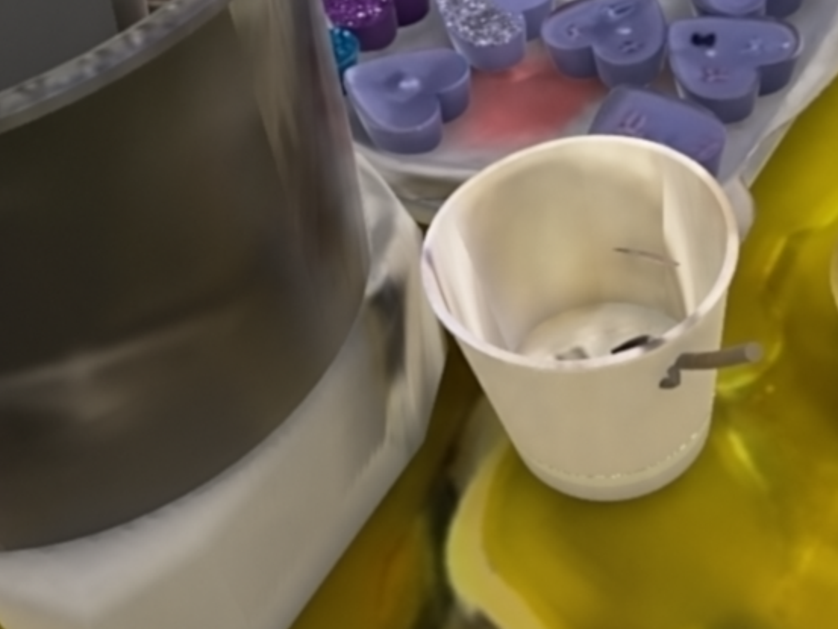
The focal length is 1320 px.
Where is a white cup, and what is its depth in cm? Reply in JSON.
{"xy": [529, 273], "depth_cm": 31.0}
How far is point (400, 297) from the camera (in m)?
0.29
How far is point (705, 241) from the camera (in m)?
0.29
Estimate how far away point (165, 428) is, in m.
0.24
